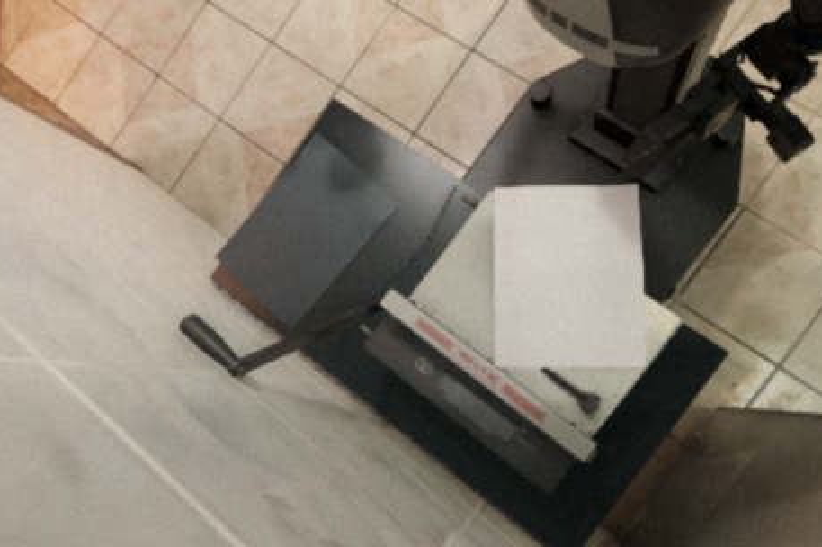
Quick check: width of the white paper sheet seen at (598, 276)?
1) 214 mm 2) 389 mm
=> 1
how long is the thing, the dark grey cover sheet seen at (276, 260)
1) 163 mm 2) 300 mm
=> 2
